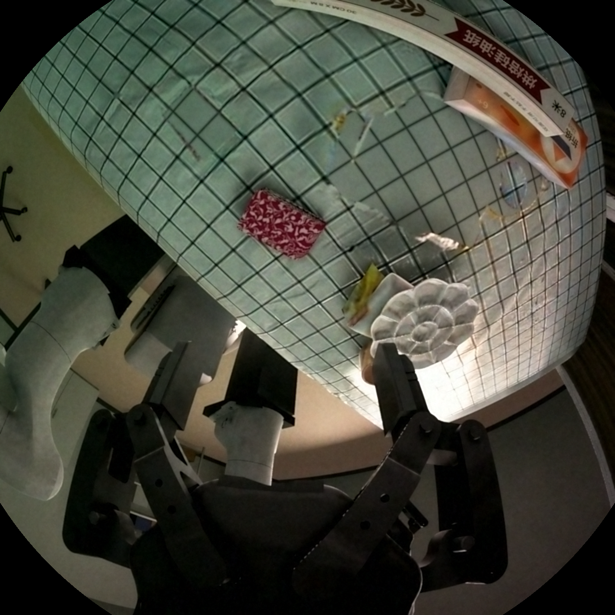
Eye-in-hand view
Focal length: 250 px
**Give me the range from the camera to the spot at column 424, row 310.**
32.6 centimetres

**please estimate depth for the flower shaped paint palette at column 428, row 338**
34.8 centimetres

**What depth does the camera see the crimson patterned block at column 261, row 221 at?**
28.4 centimetres

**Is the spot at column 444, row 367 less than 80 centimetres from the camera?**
yes

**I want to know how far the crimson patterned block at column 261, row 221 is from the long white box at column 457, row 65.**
28.3 centimetres

